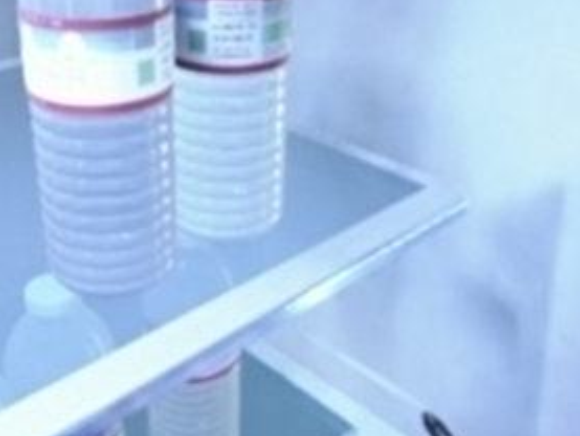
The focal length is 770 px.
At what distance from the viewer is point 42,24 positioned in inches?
11.50

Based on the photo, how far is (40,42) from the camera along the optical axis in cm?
29.7

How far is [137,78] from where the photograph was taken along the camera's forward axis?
30.8 centimetres

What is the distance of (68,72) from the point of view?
0.980 feet

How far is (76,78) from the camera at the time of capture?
0.983 feet
